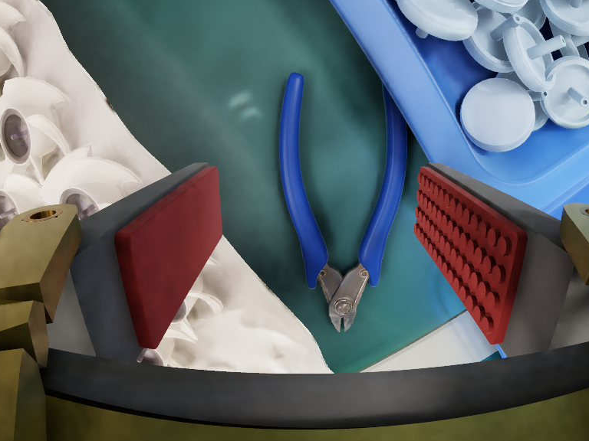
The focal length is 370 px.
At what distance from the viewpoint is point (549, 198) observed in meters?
0.125

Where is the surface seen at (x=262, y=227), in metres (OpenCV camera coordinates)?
(-0.014, 0.003, 0.168)

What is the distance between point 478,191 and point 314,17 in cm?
10.7

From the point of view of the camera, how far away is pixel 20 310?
0.022 meters

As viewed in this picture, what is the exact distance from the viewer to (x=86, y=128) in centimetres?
12.6

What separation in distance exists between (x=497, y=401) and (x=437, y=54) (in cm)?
15.0

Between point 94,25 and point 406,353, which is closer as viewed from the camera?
point 94,25

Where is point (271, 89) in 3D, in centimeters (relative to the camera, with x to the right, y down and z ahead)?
(-1.0, -5.4, 14.8)

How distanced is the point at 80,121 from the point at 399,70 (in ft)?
0.393

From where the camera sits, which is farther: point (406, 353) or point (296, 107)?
point (406, 353)

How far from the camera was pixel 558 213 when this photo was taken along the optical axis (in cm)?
15.2

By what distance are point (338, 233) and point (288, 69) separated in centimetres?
7.5

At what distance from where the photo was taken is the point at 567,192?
12.4 cm

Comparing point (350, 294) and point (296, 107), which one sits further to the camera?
point (350, 294)

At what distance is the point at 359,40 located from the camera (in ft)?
0.369

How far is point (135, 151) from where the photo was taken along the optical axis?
0.126m

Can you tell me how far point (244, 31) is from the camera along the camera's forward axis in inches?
5.51
